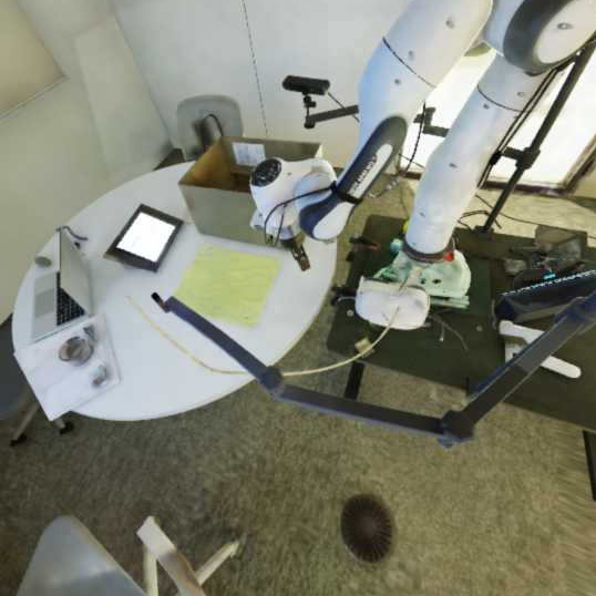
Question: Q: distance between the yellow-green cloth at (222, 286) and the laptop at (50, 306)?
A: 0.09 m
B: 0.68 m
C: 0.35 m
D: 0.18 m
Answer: B: 0.68 m

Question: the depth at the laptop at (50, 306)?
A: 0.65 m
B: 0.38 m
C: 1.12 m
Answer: C: 1.12 m

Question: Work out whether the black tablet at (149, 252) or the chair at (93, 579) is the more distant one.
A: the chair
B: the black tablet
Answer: B: the black tablet

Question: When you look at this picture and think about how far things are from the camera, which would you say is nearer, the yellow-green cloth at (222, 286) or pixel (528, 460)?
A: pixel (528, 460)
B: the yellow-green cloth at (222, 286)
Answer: B: the yellow-green cloth at (222, 286)

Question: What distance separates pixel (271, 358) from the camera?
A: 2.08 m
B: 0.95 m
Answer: B: 0.95 m

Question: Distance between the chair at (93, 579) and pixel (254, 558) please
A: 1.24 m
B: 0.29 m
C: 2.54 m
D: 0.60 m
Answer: D: 0.60 m

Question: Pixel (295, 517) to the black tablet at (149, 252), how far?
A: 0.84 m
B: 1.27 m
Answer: B: 1.27 m

